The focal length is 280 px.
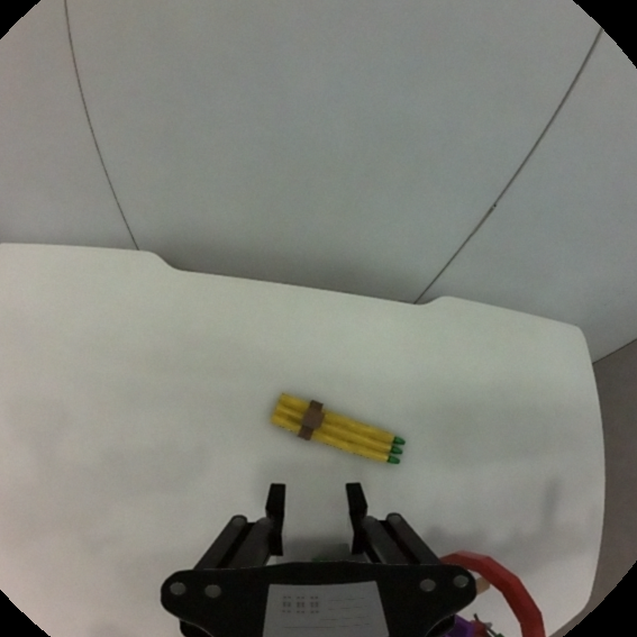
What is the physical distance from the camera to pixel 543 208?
21.8cm

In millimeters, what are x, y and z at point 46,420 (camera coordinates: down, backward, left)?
(117, -198, 303)

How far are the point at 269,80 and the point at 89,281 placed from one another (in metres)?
0.321

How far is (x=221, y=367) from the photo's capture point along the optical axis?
0.274 meters

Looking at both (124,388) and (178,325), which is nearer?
(124,388)

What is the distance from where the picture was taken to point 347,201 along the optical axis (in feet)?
0.833

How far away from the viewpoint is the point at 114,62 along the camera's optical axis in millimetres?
114

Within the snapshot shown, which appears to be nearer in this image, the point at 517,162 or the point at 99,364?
the point at 517,162

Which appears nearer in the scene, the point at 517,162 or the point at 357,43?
the point at 357,43

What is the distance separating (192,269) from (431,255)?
312 millimetres

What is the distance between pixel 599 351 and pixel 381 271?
780 mm

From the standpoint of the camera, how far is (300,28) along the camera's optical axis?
116 millimetres

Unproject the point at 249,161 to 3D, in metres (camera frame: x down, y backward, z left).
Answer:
(-0.138, -0.218, 0.059)

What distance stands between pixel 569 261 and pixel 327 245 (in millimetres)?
334

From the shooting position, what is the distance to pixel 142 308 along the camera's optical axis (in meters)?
0.284

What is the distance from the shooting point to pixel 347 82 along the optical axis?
0.498ft

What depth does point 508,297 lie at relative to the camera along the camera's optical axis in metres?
0.364
